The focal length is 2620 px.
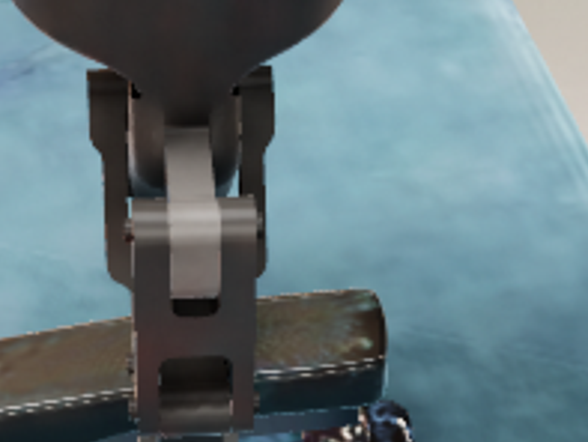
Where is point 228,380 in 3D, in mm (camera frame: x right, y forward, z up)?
(-14, 564, -34)

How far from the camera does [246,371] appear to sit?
1.764 feet

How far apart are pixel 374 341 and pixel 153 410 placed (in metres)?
0.095

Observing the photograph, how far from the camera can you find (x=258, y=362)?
2.043 ft

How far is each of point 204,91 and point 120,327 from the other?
12.2 cm

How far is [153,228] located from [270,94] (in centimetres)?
5.6

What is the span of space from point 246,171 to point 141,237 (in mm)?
50

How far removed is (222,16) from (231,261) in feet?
0.157

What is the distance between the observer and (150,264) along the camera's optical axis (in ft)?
1.699

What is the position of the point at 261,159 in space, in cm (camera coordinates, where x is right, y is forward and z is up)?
(-0.7, 55.9, 1.3)

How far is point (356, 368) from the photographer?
0.620 meters

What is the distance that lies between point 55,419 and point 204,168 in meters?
0.119

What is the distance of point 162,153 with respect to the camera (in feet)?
1.753

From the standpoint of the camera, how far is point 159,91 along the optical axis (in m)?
0.528

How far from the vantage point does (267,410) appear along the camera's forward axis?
2.059 feet

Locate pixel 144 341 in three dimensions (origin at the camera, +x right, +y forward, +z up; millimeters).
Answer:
(-30, 530, -24)

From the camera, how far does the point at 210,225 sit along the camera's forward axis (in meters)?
0.515

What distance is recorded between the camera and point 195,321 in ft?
1.732
